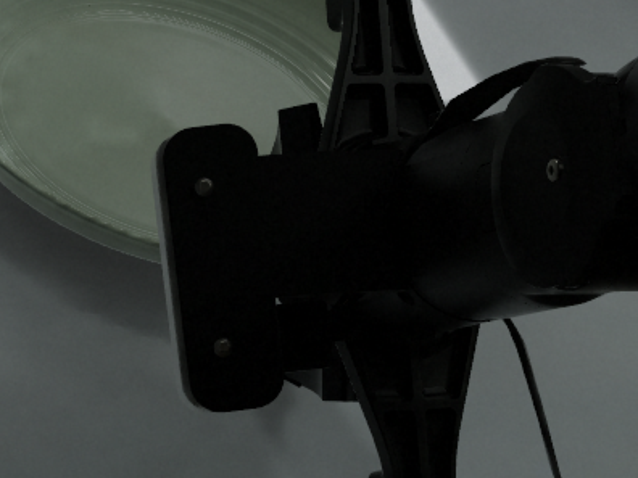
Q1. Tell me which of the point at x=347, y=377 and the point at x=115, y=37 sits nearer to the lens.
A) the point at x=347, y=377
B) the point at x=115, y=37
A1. A

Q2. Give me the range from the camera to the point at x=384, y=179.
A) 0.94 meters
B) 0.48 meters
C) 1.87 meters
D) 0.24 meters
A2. A

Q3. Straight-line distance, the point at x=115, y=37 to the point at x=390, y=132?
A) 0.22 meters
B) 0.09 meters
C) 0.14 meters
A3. A

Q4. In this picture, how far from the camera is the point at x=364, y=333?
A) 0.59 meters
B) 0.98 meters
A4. B

